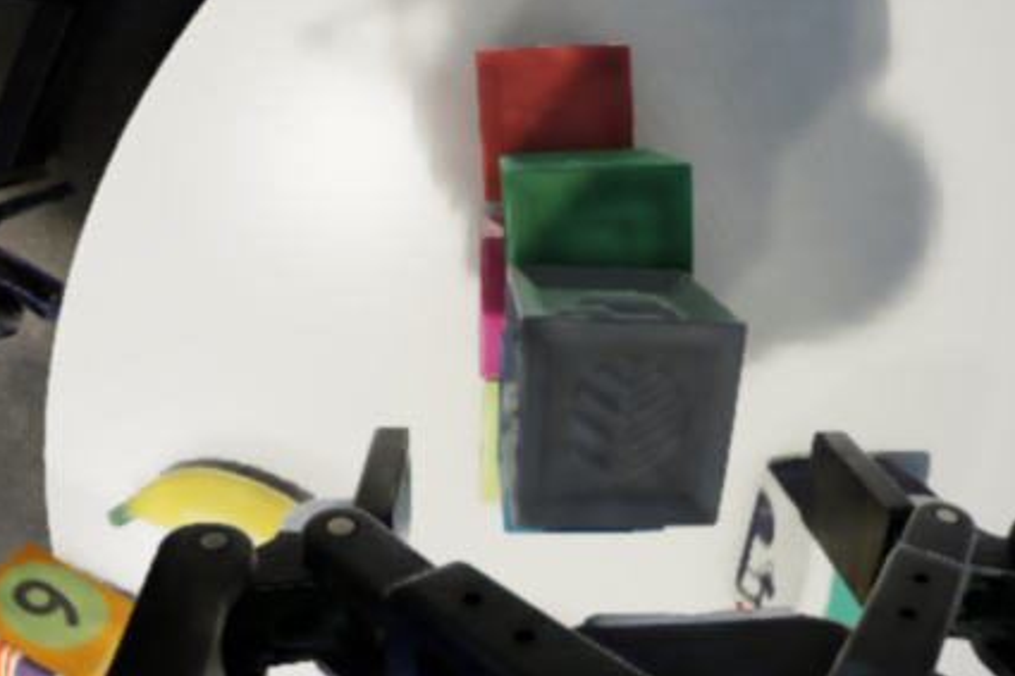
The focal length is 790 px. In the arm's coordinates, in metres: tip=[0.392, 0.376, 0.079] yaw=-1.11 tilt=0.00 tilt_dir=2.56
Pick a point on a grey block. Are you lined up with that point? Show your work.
Grey block: at (591, 345)
Spot straight below the gripper: (595, 417)
Offset right in the image ≈ -0.003 m
Offset up in the image ≈ 0.019 m
Image right, in the arm's axes = (cos(yaw), sin(yaw)) = (cos(-1.11), sin(-1.11)) = (0.445, -0.896)
Image up, in the arm's axes = (-sin(yaw), cos(yaw)) = (0.896, 0.445)
Move = offset right · image right + offset up · image up = -0.003 · (0.445, -0.896) + 0.019 · (0.896, 0.445) = (0.016, 0.011) m
Goal = tip + move = (0.392, 0.376) + (0.016, 0.011) = (0.408, 0.387) m
Length of the move = √(0.016² + 0.011²) = 0.019 m
Lined up (within 0.02 m)? 0.019 < 0.02, so yes
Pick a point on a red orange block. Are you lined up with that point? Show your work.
Red orange block: at (524, 80)
Spot straight below the gripper: (595, 417)
Offset right in the image ≈ -0.013 m
Offset up in the image ≈ 0.080 m
Image right, in the arm's axes = (cos(yaw), sin(yaw)) = (cos(-1.11), sin(-1.11)) = (0.445, -0.896)
Image up, in the arm's axes = (-sin(yaw), cos(yaw)) = (0.896, 0.445)
Move = offset right · image right + offset up · image up = -0.013 · (0.445, -0.896) + 0.080 · (0.896, 0.445) = (0.066, 0.047) m
Goal = tip + move = (0.392, 0.376) + (0.066, 0.047) = (0.458, 0.423) m
Length of the move = √(0.066² + 0.047²) = 0.081 m
Lined up (within 0.02 m)? 0.081 ≥ 0.02, so no
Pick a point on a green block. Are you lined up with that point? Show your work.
Green block: at (562, 204)
Spot straight below the gripper: (595, 417)
Offset right in the image ≈ -0.005 m
Offset up in the image ≈ 0.044 m
Image right, in the arm's axes = (cos(yaw), sin(yaw)) = (cos(-1.11), sin(-1.11)) = (0.445, -0.896)
Image up, in the arm's axes = (-sin(yaw), cos(yaw)) = (0.896, 0.445)
Move = offset right · image right + offset up · image up = -0.005 · (0.445, -0.896) + 0.044 · (0.896, 0.445) = (0.037, 0.024) m
Goal = tip + move = (0.392, 0.376) + (0.037, 0.024) = (0.429, 0.400) m
Length of the move = √(0.037² + 0.024²) = 0.044 m
Lined up (within 0.02 m)? 0.044 ≥ 0.02, so no
